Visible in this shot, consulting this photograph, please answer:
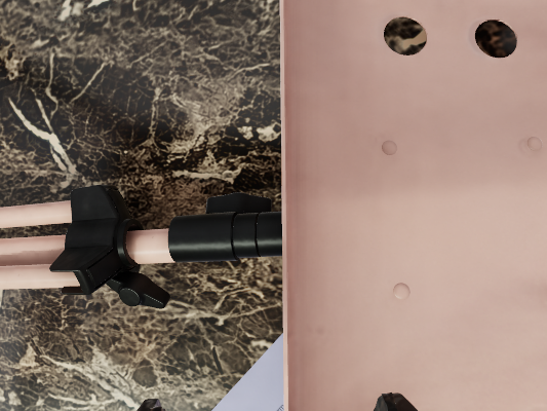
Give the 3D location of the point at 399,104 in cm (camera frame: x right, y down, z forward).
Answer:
(5.6, -4.5, 19.4)

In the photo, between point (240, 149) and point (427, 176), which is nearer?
point (427, 176)

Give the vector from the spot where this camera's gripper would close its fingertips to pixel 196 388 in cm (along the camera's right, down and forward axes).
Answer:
(-4.8, 6.9, 17.6)

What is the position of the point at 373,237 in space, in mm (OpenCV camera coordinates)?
(41, 13, 180)

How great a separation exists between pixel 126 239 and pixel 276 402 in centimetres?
13.0

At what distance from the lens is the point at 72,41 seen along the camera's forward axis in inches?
12.29

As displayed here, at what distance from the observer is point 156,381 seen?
27.7 cm

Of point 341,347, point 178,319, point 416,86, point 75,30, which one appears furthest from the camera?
point 75,30

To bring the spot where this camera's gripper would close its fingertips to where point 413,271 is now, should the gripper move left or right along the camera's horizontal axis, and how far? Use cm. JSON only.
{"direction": "right", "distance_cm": 5.6}

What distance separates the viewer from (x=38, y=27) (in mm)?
319

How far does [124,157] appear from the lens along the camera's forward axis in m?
0.296

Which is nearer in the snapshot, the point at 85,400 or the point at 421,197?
the point at 421,197

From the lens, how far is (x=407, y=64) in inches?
7.82

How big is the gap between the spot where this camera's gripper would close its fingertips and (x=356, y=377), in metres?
0.081

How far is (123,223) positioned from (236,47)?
0.137 meters

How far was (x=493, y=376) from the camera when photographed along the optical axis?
171 mm

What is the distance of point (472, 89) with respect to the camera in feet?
0.648

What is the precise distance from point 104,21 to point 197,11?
69 mm

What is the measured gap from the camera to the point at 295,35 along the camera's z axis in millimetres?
199

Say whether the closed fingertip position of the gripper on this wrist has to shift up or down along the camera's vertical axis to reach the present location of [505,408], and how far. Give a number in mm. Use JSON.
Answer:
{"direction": "down", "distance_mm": 33}

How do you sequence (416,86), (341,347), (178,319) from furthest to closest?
(178,319), (416,86), (341,347)

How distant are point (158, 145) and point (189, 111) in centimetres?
3.1

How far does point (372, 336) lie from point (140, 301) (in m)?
0.125

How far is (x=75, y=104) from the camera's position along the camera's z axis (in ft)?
1.007

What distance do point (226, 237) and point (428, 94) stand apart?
0.372 ft

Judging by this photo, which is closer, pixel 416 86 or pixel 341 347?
pixel 341 347

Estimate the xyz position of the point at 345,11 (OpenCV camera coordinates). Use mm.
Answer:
(33, -90, 203)
